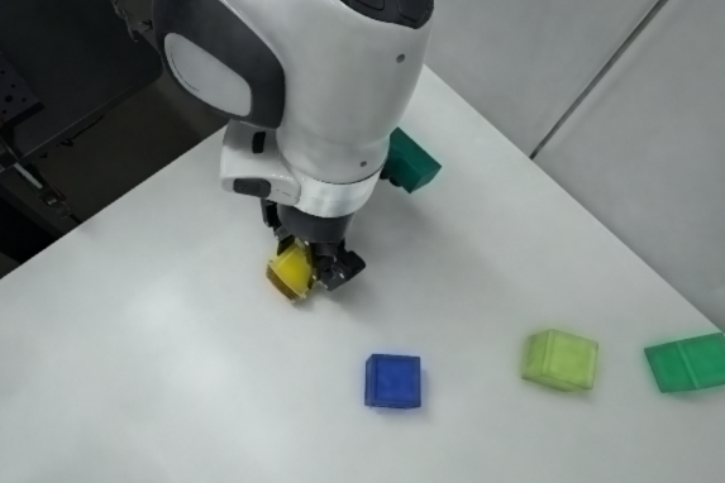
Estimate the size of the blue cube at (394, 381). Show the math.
Physical size ≈ 6.2 cm
Edges: (365, 380), (419, 382)
Apparent size = √((419 - 365)² + (382 - 380)²) = 54 px
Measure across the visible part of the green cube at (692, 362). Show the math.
Physical size ≈ 5.4 cm
Edges: (688, 339), (698, 389)
Apparent size = √((698 - 688)² + (389 - 339)²) = 51 px
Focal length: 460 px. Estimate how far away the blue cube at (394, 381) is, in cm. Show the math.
Depth = focal length · physical size / apparent size = 460 · 6.2 / 54 = 52.8 cm
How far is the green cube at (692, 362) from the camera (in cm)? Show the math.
Depth = focal length · physical size / apparent size = 460 · 5.4 / 51 = 48.7 cm
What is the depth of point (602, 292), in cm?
57.8
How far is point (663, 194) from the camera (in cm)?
51.4
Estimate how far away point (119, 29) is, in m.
0.57
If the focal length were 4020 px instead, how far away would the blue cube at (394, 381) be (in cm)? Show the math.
Depth = focal length · physical size / apparent size = 4020 · 6.2 / 54 = 461.6 cm
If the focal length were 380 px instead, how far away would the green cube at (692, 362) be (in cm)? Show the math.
Depth = focal length · physical size / apparent size = 380 · 5.4 / 51 = 40.2 cm
